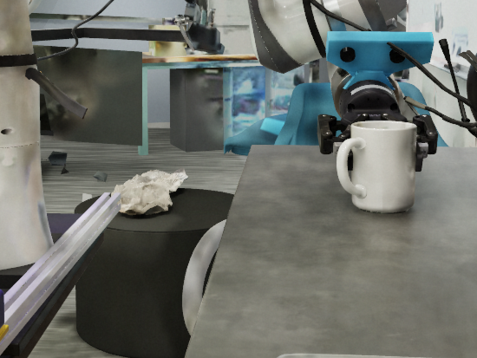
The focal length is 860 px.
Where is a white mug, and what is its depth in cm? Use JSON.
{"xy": [390, 192], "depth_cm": 97.0}
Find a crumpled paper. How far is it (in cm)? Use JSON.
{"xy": [139, 198], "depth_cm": 287.6}
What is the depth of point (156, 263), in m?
2.627
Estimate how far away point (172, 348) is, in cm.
265.3
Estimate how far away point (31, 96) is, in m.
0.982
